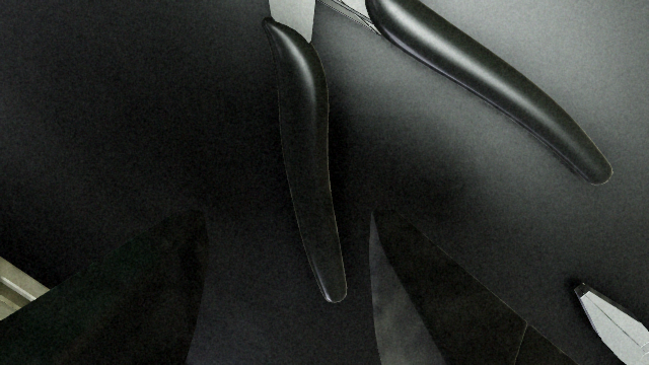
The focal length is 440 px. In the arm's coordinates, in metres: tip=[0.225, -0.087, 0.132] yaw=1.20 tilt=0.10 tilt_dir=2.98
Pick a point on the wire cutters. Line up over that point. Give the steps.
Wire cutters: at (497, 80)
Going straight down, the gripper lands at: (305, 149)
Offset right in the picture ≈ 0.051 m
Offset up in the picture ≈ 0.020 m
Picture right, in the arm's axes = (cos(yaw), sin(yaw)) = (cos(1.20), sin(1.20)) = (0.362, 0.932)
Picture up, in the arm's axes = (-sin(yaw), cos(yaw)) = (-0.932, 0.362)
Move = offset right × picture right + offset up × picture up = 0.051 × (0.362, 0.932) + 0.020 × (-0.932, 0.362) = (0.000, 0.055) m
Goal = tip + move = (0.225, -0.087) + (0.000, 0.055) = (0.225, -0.032) m
Distance to move = √(0.000² + 0.055²) = 0.055 m
Lined up before the move (within 0.02 m)? 0.055 ≥ 0.02, so no
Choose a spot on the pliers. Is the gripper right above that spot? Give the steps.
Pliers: at (636, 342)
Going straight down, the gripper lands at: (305, 149)
Offset right in the picture ≈ 0.111 m
Offset up in the picture ≈ -0.067 m
Picture right, in the arm's axes = (cos(yaw), sin(yaw)) = (cos(1.20), sin(1.20)) = (0.362, 0.932)
Picture up, in the arm's axes = (-sin(yaw), cos(yaw)) = (-0.932, 0.362)
Move = offset right × picture right + offset up × picture up = 0.111 × (0.362, 0.932) + (-0.067) × (-0.932, 0.362) = (0.103, 0.079) m
Goal = tip + move = (0.225, -0.087) + (0.103, 0.079) = (0.328, -0.008) m
Distance to move = √(0.103² + 0.079²) = 0.130 m
Lined up (within 0.02 m)? 0.130 ≥ 0.02, so no
